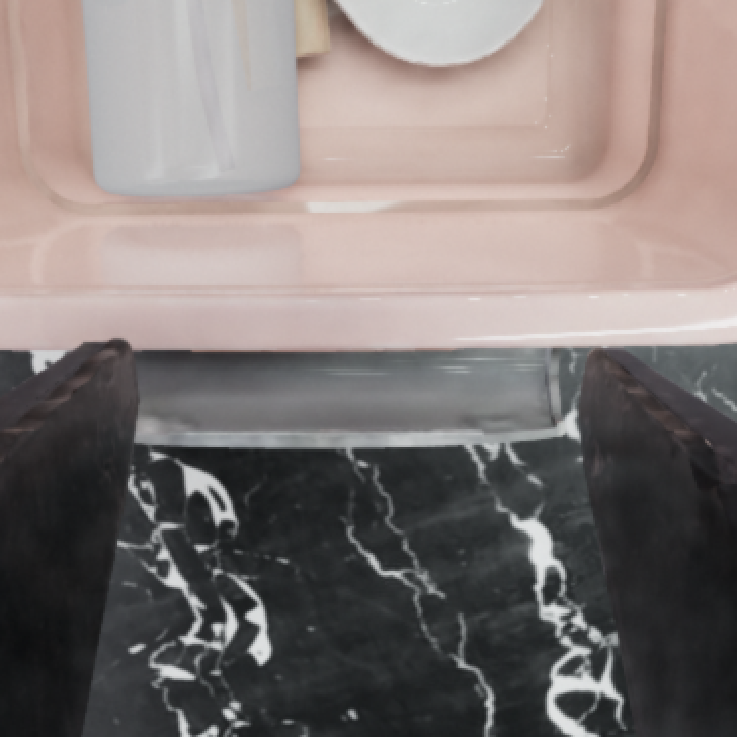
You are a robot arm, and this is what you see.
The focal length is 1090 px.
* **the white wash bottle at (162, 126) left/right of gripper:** left
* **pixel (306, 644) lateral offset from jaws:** 0.6 in to the left
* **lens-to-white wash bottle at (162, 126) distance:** 11.3 in
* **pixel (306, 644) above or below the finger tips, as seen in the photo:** below
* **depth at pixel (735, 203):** 9.7 in
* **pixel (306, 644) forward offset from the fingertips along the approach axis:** 1.9 in
